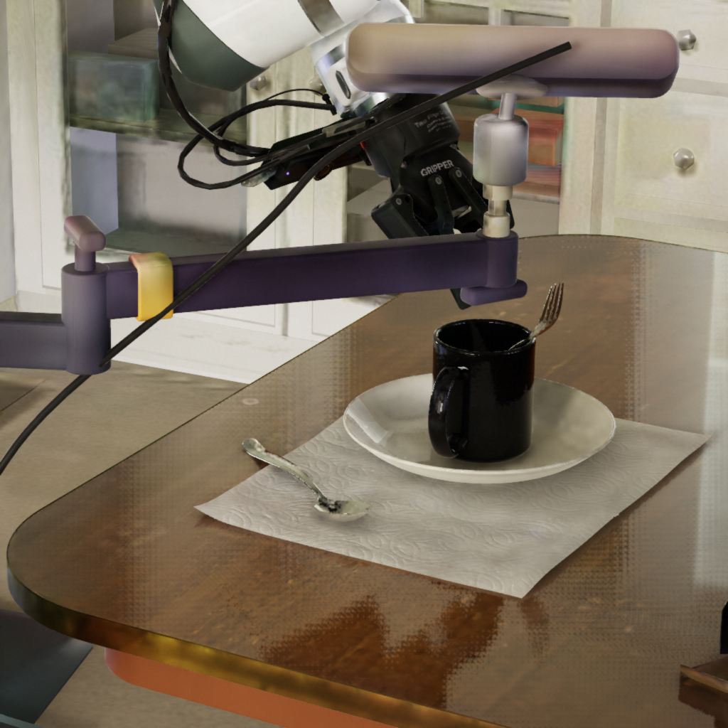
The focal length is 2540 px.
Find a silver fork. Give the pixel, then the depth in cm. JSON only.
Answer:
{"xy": [547, 325], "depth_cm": 199.4}

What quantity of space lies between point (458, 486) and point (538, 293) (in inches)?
19.23

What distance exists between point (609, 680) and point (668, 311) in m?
0.76

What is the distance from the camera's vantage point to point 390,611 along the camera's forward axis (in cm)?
180.1

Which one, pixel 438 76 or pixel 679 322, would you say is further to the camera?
pixel 679 322

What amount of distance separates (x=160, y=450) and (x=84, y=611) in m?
0.30

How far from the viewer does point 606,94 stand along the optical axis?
1.34 m

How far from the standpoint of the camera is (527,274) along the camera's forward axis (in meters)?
2.51

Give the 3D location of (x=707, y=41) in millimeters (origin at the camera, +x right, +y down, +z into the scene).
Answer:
(521, -490, 3863)

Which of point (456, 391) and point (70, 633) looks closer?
point (70, 633)

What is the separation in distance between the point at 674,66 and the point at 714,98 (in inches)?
103.54

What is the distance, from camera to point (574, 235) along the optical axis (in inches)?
103.45

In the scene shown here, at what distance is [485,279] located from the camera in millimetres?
1359

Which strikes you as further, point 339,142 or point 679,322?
point 679,322

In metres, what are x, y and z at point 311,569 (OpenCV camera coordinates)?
(-0.038, 0.151, 1.865)

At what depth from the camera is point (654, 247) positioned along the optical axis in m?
2.60

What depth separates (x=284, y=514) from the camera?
195.4 centimetres

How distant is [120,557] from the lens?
188.2cm

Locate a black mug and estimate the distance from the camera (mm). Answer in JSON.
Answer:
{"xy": [493, 414], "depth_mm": 2016}

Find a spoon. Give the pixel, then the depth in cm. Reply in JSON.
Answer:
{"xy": [329, 512], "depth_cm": 191.3}
